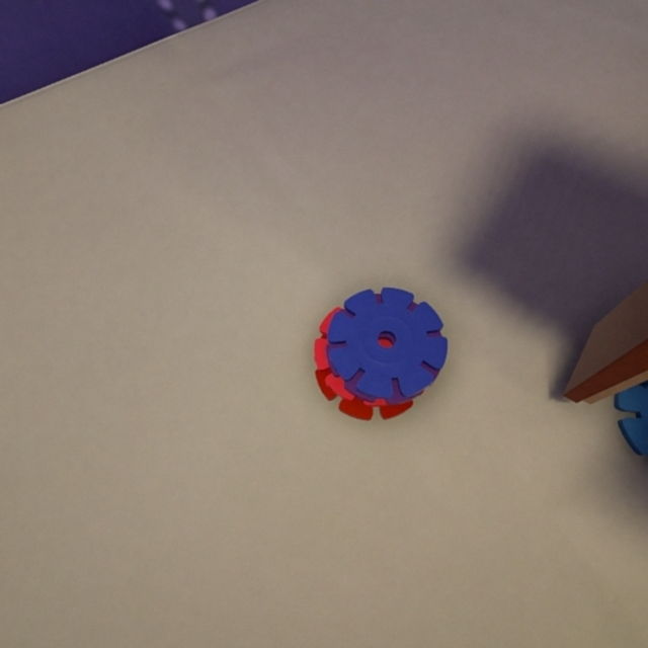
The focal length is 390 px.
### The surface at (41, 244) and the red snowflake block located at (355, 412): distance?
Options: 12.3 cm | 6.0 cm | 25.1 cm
12.3 cm

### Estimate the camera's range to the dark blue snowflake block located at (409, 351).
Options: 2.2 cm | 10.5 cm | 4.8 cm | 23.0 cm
10.5 cm

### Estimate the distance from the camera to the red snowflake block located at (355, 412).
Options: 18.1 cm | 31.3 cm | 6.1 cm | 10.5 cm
10.5 cm

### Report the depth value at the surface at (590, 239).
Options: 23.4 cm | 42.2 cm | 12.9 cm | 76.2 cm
12.9 cm

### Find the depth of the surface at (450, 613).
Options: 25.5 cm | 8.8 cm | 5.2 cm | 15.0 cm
8.8 cm

